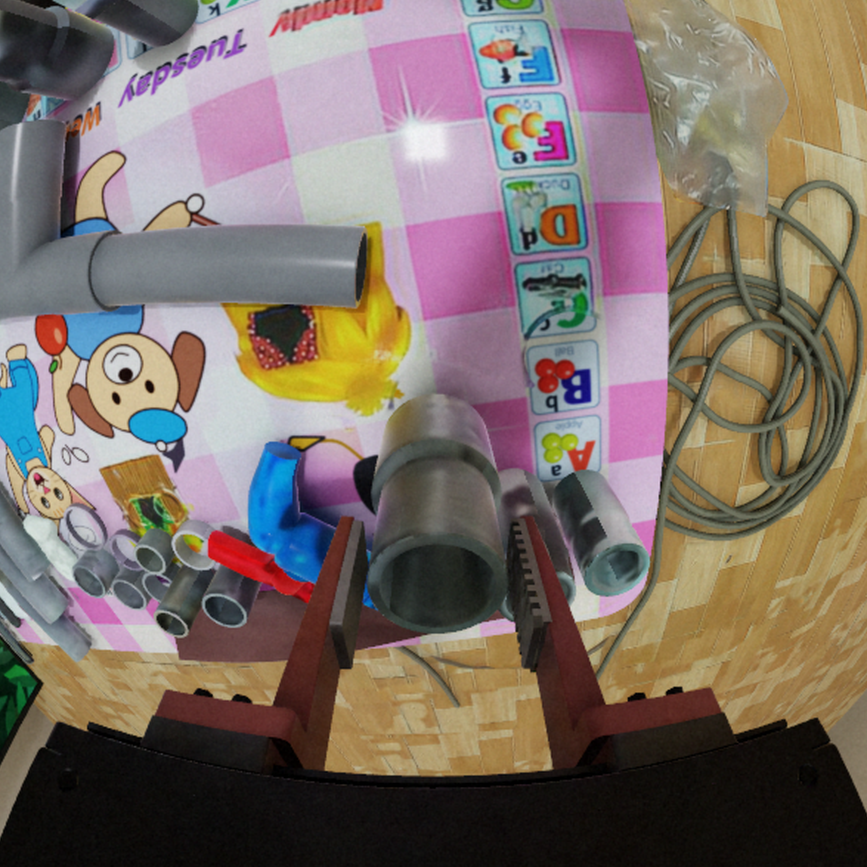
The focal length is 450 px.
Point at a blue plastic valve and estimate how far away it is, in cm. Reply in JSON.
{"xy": [281, 556], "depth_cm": 21.4}
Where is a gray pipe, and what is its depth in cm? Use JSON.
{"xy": [232, 251], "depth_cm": 14.0}
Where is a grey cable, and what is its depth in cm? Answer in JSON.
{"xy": [776, 482], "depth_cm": 57.5}
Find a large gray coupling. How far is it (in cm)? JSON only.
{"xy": [458, 492], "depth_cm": 12.4}
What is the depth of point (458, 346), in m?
0.194
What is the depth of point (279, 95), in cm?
13.3
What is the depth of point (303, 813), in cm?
4.8
